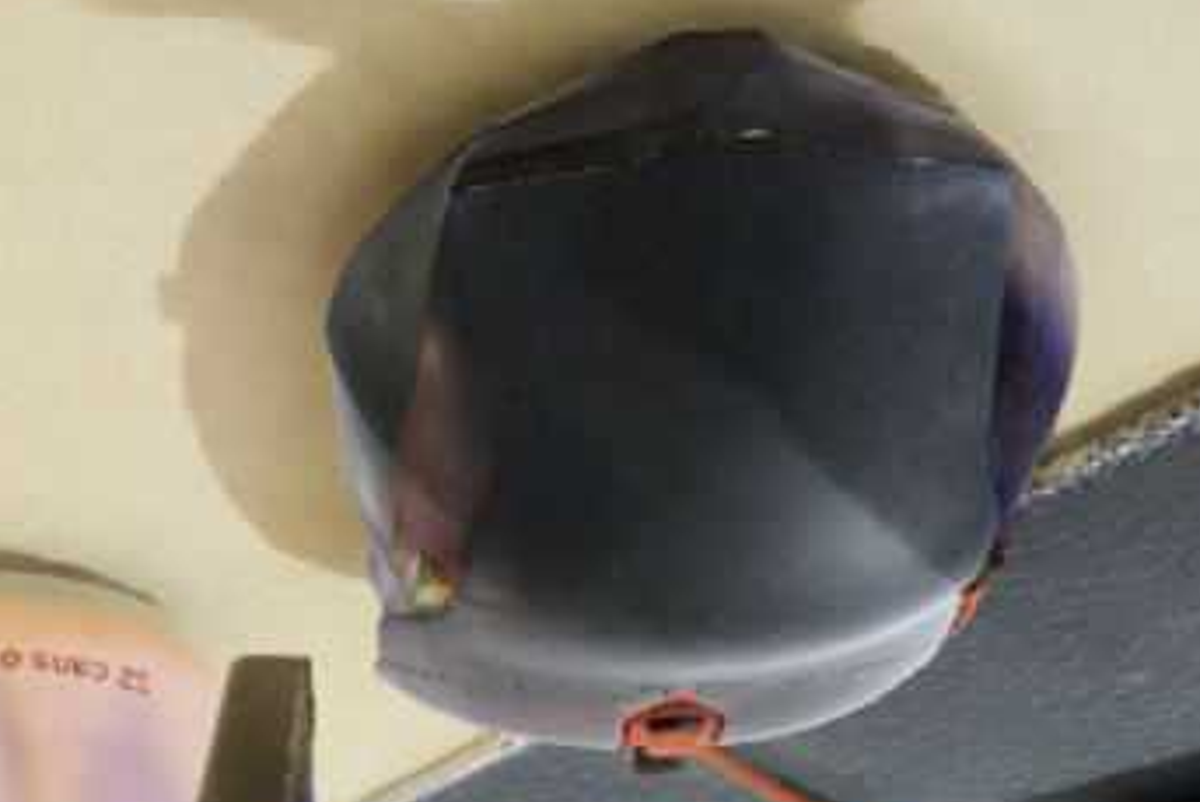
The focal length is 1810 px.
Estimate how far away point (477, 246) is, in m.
0.147
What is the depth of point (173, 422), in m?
0.204
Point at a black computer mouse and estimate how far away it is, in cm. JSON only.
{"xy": [750, 411], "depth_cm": 14.6}
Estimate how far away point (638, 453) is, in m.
0.149
